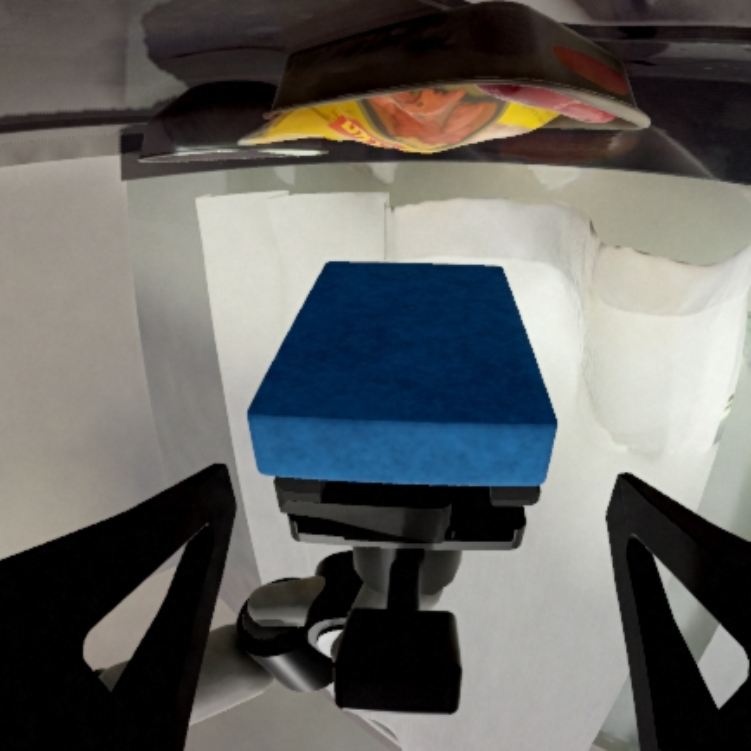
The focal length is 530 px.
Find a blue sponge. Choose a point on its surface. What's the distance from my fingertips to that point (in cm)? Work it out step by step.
Where the fingertips would meet: pixel (421, 495), depth ≈ 11.5 cm
Blue sponge: pixel (445, 400), depth ≈ 12.3 cm
Forward = object depth - fingertip depth = 12.3 - 11.5 = 0.8 cm
Right of the fingertips ≈ 0.6 cm
Down from the fingertips ≈ -2.1 cm
Straight-line distance = sqrt(forward^2 + right^2 + down^2) = sqrt(0.8^2 + 0.6^2 + (-2.1)^2) = 2.3 cm
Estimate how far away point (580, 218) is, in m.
0.53
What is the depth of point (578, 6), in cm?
36.0
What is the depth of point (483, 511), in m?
0.23
